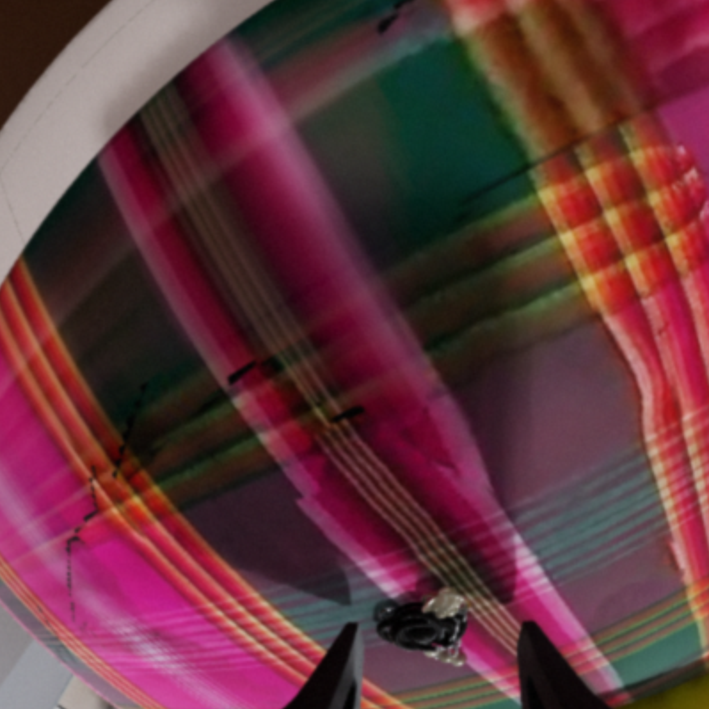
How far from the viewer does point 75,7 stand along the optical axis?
44.8 cm

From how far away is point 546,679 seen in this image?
0.068 meters

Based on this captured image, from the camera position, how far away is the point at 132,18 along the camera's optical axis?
0.525 meters

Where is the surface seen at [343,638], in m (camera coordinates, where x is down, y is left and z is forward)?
(0.070, 0.005, 0.092)

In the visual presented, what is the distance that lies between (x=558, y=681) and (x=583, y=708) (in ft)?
0.033

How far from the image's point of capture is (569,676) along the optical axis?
6.6 centimetres

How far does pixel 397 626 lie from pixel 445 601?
0.017 meters

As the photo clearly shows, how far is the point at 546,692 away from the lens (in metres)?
0.067

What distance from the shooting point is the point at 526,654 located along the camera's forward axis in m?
0.085

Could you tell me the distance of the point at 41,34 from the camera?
451mm

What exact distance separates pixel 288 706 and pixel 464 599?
2.17 inches

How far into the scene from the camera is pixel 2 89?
497 millimetres

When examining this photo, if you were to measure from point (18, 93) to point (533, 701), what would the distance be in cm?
99.4

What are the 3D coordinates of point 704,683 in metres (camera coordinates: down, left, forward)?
(0.161, -0.151, 0.112)

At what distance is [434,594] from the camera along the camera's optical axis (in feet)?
0.330

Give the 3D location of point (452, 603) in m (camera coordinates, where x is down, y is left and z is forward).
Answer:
(0.066, -0.023, 0.099)
